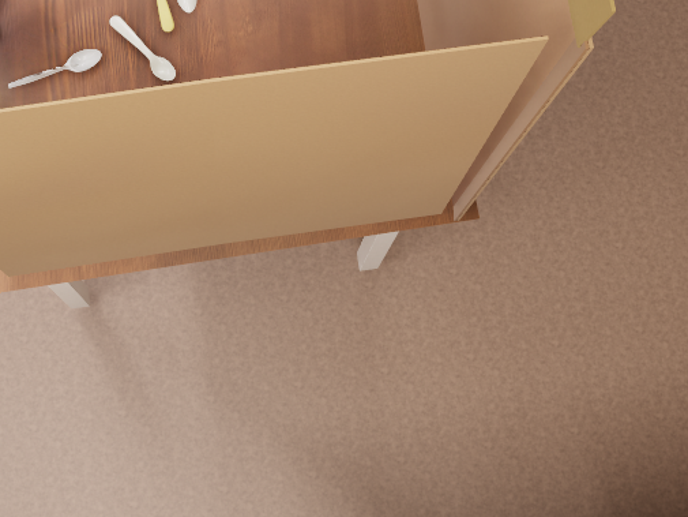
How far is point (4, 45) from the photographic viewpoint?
1891 mm

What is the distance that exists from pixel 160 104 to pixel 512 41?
365 mm

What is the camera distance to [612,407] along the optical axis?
260.5cm

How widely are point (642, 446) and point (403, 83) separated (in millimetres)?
1633

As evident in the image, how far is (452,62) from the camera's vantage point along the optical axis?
1160mm

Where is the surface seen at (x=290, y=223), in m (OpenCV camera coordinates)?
(-0.085, -0.057, 1.781)

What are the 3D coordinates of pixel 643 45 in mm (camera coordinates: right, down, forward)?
(738, -526, 2786)

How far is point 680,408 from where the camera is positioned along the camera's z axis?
2.616 m

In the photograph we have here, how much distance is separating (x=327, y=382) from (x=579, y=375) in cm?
57.7

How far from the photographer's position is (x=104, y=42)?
1.906 metres

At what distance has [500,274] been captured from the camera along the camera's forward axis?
2.644 meters

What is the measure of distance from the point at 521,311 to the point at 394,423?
1.291 ft

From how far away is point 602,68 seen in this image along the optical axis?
9.074 ft

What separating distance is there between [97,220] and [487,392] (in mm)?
1279

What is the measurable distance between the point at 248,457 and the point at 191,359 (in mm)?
254

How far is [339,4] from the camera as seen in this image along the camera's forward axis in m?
1.953

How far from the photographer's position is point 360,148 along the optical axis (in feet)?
4.663

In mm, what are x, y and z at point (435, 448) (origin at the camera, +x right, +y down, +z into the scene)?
(203, 423, 2555)
